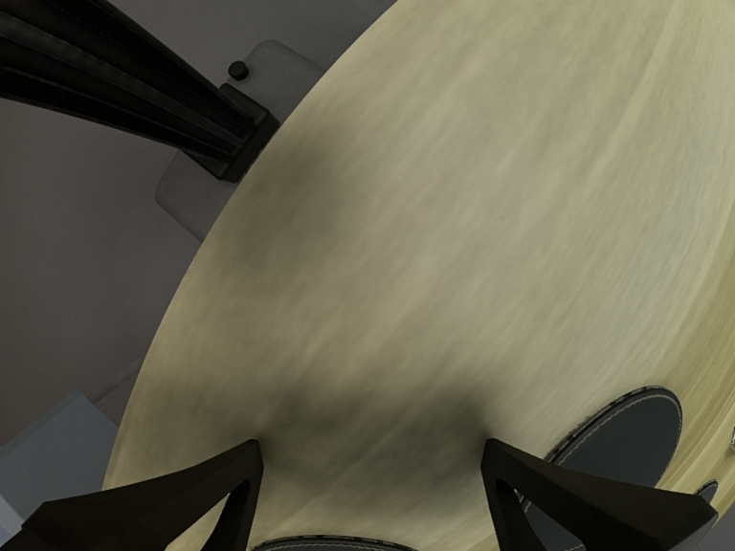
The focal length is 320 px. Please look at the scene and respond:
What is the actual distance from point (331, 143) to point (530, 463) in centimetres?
10.0

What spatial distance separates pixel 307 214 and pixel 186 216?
0.667 m

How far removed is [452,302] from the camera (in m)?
0.089

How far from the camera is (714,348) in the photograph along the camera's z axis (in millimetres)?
95

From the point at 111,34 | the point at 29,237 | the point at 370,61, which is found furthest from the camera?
the point at 29,237

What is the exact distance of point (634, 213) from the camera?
0.084m

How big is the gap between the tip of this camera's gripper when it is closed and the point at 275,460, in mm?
35

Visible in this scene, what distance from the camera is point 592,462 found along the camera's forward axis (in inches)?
3.78

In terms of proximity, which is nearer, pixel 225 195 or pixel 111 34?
pixel 111 34

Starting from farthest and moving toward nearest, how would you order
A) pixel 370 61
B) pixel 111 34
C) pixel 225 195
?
pixel 225 195, pixel 111 34, pixel 370 61

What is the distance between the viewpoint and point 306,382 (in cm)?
9.3

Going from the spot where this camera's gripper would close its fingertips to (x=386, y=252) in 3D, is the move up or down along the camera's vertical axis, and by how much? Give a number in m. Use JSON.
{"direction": "up", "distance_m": 0.068}

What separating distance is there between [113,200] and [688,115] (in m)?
1.202

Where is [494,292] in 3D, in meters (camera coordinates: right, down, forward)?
(0.036, 0.005, 0.088)

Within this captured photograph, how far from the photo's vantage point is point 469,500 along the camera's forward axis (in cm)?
10.4

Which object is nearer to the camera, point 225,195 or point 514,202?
point 514,202

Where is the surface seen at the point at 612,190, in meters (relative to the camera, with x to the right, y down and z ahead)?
(0.080, -0.028, 0.083)

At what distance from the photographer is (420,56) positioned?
76mm

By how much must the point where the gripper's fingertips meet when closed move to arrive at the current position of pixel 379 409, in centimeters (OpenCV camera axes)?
(0.2, -2.0, -0.2)

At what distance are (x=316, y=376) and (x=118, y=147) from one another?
1120 millimetres

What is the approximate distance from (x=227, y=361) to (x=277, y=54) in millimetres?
703

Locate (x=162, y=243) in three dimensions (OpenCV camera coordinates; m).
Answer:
(-0.605, -0.095, 0.820)

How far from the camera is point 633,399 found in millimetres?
93

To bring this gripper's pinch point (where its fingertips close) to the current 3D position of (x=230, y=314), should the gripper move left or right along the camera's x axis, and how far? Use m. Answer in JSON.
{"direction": "left", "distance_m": 0.042}

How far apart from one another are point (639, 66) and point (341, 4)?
95.6 cm

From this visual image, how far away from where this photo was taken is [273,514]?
0.344ft
